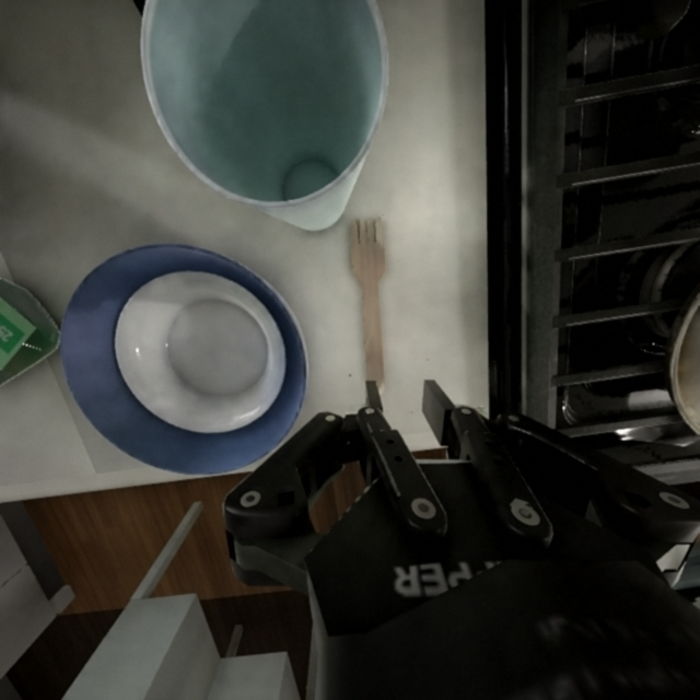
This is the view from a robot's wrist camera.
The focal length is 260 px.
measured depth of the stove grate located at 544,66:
172mm
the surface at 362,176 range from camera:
216mm
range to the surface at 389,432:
99mm
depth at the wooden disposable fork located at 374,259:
228mm
